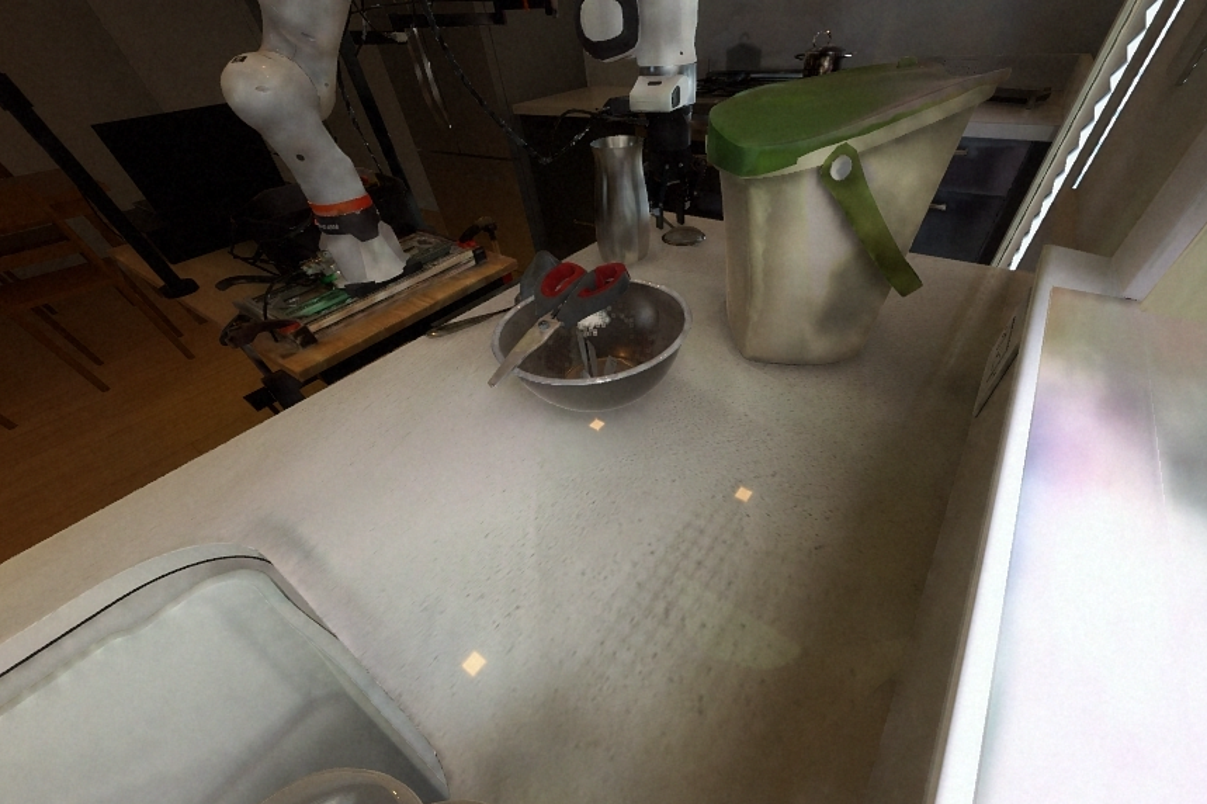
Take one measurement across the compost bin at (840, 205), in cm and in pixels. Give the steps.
Physical size: about 24.2 cm
Edge pixels: (852, 68), (884, 302)
Size in the image = sqrt((884 - 852)^2 + (302 - 68)^2) = 236 px
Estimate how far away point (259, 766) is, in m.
0.434
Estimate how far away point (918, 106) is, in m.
0.288
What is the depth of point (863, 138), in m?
0.302
